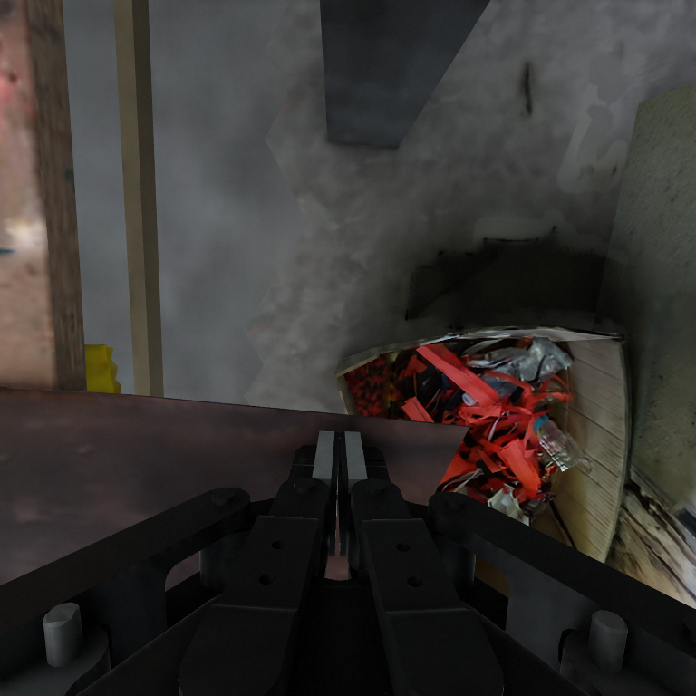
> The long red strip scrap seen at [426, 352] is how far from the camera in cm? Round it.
~89 cm
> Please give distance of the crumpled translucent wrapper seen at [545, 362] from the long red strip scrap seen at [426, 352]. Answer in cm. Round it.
~26 cm
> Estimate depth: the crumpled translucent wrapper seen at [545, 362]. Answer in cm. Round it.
~95 cm
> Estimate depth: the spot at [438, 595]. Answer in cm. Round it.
~7 cm
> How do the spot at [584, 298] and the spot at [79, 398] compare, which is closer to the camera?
the spot at [79, 398]
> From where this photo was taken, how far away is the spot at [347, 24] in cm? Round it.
~44 cm
